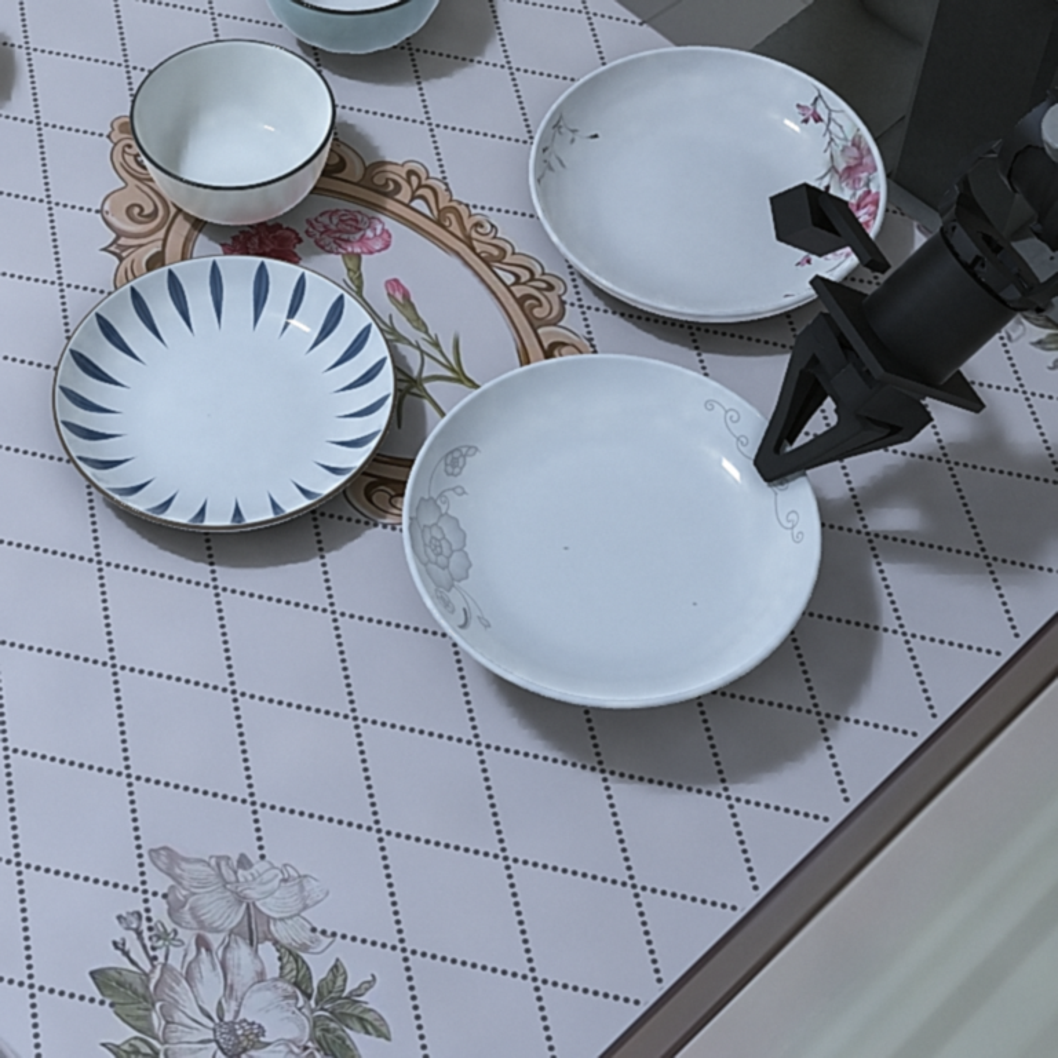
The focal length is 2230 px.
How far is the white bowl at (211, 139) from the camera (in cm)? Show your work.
Real size ≈ 11.4 cm
Edges: (131, 131), (333, 131)
Size in pixels = 333 - 131 = 202 px
Distance from the camera = focal length · real size / size in pixels = 2230 · 11.4 / 202 = 125.9 cm
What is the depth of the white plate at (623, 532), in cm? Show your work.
Real size ≈ 21.1 cm
Edges: (402, 531), (820, 531)
Size in pixels = 820 - 402 = 418 px
Distance from the camera = focal length · real size / size in pixels = 2230 · 21.1 / 418 = 112.6 cm
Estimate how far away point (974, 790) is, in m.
1.117
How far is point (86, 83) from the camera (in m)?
1.360
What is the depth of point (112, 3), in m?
1.398
